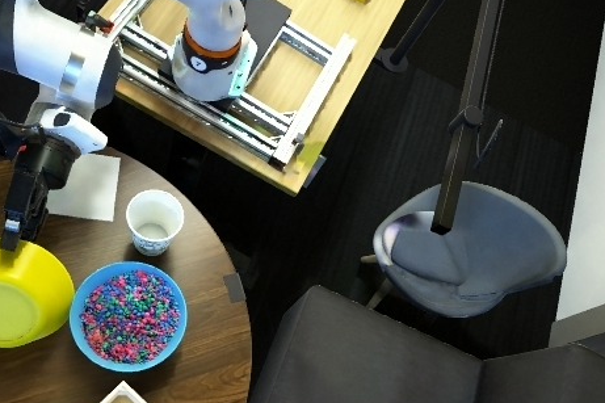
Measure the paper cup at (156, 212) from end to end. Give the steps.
Actual size ≈ 10.5 cm
Edge pixels: (134, 244), (170, 194)
Size in the image = sqrt((170 - 134)^2 + (244 - 194)^2) = 62 px
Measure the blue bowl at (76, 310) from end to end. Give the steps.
Actual size ≈ 17.4 cm
Edge pixels: (69, 316), (186, 316)
Size in the image = 186 - 69 = 117 px
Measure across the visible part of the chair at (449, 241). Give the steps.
Actual size ≈ 44.1 cm
Edge pixels: (426, 189), (482, 313)
Size in the image = sqrt((482 - 426)^2 + (313 - 189)^2) = 136 px
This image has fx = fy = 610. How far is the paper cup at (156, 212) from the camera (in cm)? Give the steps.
Depth = focal length * actual size / size in the image = 610 * 10.5 / 62 = 103.3 cm
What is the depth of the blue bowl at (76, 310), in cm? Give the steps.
Depth = focal length * actual size / size in the image = 610 * 17.4 / 117 = 90.7 cm
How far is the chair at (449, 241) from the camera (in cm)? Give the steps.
Depth = focal length * actual size / size in the image = 610 * 44.1 / 136 = 197.8 cm
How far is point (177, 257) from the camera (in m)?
1.073
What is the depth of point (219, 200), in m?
2.275
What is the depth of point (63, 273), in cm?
91.2
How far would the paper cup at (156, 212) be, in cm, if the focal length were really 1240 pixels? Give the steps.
Depth = focal length * actual size / size in the image = 1240 * 10.5 / 62 = 210.0 cm
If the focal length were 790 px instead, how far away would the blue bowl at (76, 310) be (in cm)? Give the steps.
Depth = focal length * actual size / size in the image = 790 * 17.4 / 117 = 117.5 cm
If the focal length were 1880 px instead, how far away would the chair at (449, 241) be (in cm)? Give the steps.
Depth = focal length * actual size / size in the image = 1880 * 44.1 / 136 = 609.6 cm
